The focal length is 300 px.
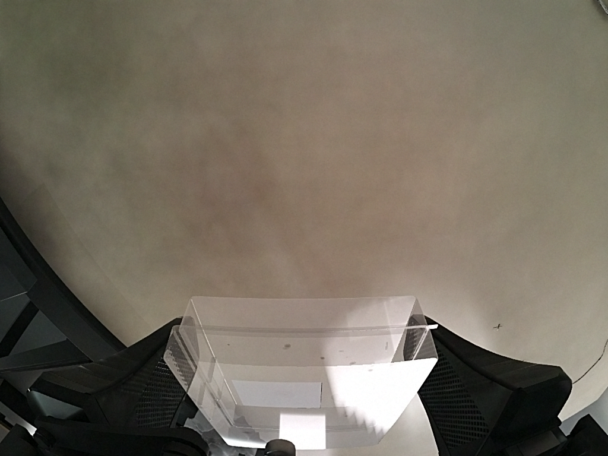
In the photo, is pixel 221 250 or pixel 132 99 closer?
pixel 132 99

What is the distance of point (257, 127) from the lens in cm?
13.8

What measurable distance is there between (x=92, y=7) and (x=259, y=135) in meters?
0.12

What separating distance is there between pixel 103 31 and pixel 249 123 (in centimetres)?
9.5

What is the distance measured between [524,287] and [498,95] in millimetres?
156

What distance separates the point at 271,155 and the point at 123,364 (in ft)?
0.37

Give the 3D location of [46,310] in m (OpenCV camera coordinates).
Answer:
(-0.240, 0.077, 0.202)

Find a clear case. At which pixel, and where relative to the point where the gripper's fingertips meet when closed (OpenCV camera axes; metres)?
(299,399), offset (0.000, 0.018, -0.019)

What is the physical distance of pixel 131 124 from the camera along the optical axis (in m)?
0.13

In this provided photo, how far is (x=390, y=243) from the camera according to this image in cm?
17.2

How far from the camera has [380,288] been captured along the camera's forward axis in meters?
0.19

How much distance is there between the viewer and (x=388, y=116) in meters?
0.13

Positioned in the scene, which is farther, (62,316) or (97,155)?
(62,316)

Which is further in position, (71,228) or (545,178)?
(71,228)

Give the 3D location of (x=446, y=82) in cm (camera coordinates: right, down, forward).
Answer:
(6.9, -7.0, 12.3)

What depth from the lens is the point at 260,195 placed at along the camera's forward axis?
156 mm

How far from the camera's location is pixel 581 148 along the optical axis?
134mm

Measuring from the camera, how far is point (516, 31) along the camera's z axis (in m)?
0.10
